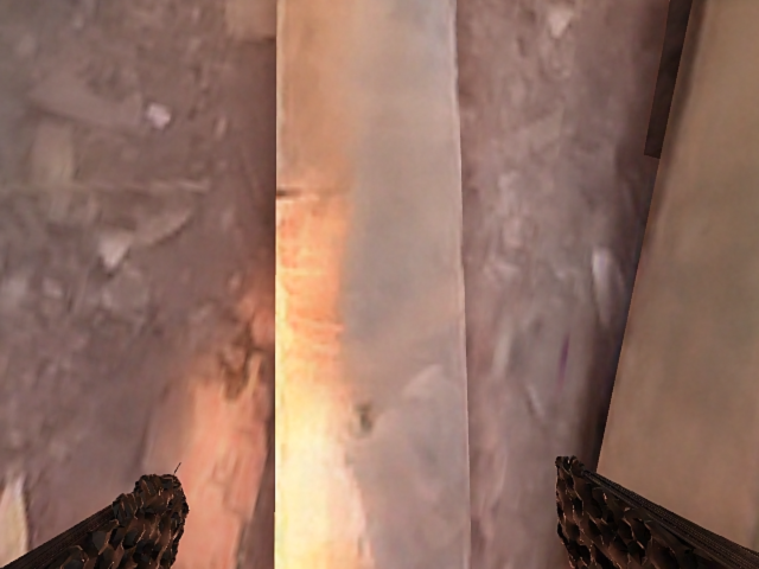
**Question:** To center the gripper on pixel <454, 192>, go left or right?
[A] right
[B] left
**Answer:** A

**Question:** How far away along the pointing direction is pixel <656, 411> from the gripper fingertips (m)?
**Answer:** 0.020 meters.

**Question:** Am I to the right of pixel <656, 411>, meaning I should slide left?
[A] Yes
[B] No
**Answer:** B

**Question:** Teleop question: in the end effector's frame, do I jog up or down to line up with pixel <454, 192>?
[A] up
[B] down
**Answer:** A

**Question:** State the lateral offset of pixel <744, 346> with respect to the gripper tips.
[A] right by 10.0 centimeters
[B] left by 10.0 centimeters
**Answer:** A

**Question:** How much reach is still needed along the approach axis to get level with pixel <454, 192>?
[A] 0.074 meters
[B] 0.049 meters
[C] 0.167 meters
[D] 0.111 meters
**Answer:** B

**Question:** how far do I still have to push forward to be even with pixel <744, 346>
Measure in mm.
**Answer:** 11 millimeters.

